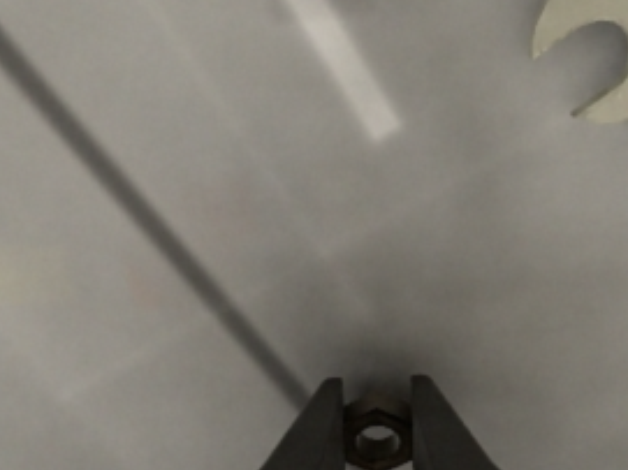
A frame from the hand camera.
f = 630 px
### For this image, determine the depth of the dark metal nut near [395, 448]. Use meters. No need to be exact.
0.11 m

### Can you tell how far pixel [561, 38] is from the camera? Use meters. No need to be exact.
0.09 m

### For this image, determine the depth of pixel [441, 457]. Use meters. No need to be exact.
0.08 m

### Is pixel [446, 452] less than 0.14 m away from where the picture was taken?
yes

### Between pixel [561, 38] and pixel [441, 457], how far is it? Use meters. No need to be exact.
0.06 m

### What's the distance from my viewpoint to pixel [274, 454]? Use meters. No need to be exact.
0.08 m

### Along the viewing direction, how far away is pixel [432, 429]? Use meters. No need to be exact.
0.09 m

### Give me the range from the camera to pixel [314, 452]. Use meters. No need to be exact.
0.08 m

